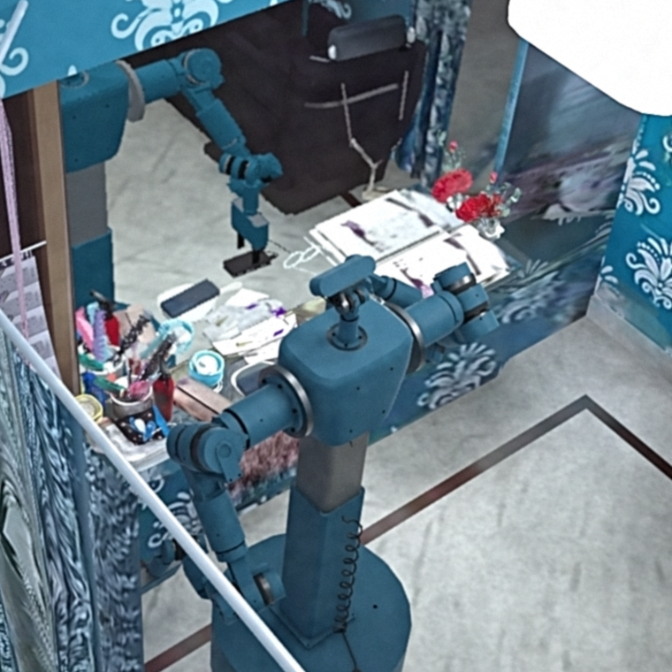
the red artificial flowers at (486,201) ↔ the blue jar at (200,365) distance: 1.04 m
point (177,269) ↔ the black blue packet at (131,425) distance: 0.42 m
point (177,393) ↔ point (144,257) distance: 0.44 m
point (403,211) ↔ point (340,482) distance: 1.00 m
